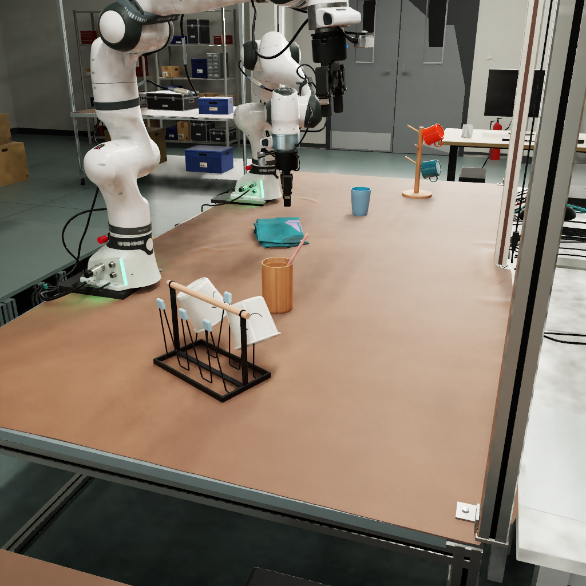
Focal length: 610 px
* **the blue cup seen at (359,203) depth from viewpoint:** 2.40 metres
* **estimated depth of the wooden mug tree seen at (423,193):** 2.73 metres
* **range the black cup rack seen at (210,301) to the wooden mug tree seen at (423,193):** 1.76 metres
